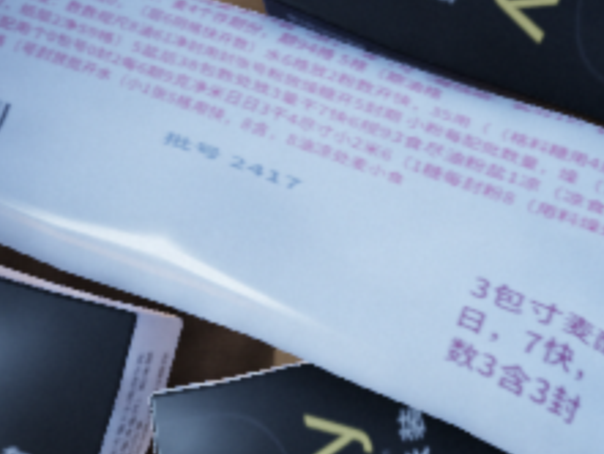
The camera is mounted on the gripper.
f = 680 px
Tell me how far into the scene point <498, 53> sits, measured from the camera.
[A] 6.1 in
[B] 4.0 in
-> B
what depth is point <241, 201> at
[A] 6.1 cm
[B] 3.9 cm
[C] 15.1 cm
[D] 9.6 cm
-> D
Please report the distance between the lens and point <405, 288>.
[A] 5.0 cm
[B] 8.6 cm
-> B
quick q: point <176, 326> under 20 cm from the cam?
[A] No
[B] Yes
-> B
